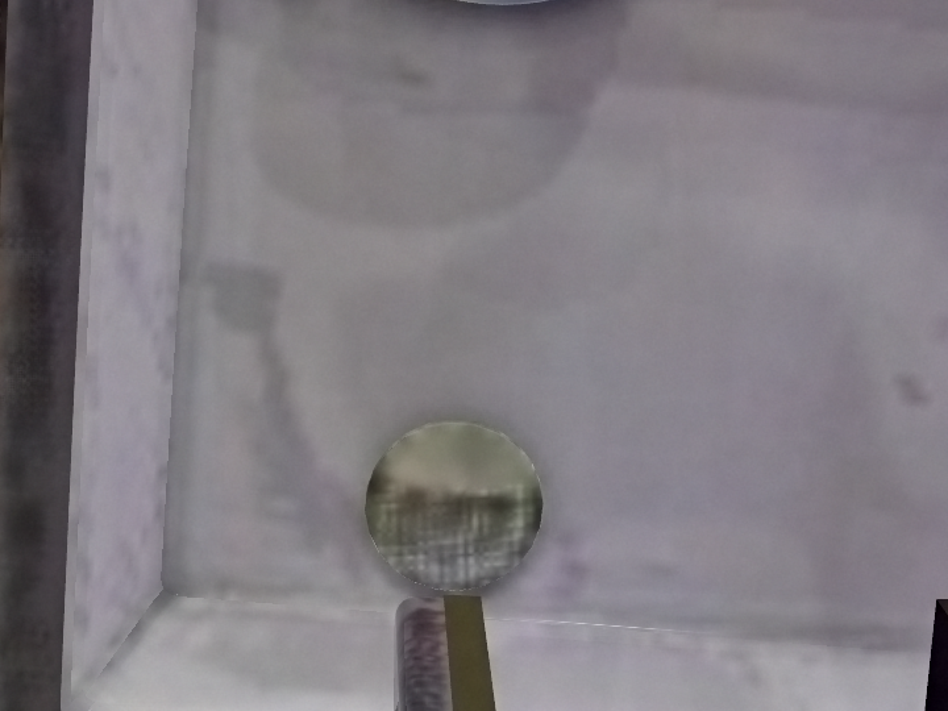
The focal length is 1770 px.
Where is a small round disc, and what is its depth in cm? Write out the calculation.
Pixel: (482, 510)
Opposite edges: (367, 520), (541, 489)
Size in pixels = √((541 - 367)² + (520 - 489)²) = 177 px
Actual size ≈ 2.1 cm
Distance from the camera = focal length · actual size / size in pixels = 1770 · 2.1 / 177 = 21.0 cm
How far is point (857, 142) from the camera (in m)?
0.203
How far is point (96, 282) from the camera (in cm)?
18.2
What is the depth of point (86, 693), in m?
0.195
